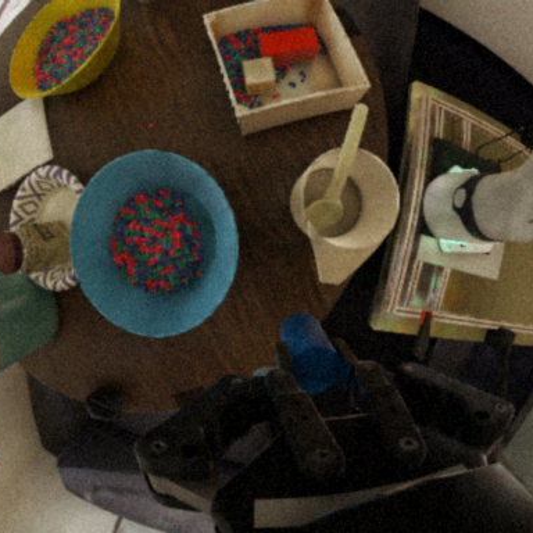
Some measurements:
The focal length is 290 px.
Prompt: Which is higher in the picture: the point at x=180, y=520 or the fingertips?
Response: The fingertips.

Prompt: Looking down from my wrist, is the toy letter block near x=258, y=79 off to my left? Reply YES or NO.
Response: YES.

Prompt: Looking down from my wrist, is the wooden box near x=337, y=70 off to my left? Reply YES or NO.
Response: NO.

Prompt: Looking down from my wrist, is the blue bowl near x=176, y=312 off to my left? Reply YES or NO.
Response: YES.

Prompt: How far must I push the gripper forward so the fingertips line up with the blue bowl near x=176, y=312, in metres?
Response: 0.116 metres.

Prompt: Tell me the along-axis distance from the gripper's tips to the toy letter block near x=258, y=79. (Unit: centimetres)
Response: 10.9 centimetres.

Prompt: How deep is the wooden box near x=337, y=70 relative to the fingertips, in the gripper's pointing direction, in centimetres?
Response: 13.6 centimetres.

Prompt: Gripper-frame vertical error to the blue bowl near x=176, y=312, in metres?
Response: Down: 0.010 metres.

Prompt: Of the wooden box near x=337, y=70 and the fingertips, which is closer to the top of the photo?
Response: The wooden box near x=337, y=70.

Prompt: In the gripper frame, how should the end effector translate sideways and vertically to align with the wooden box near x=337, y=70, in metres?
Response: Right: 0.058 metres and up: 0.259 metres.

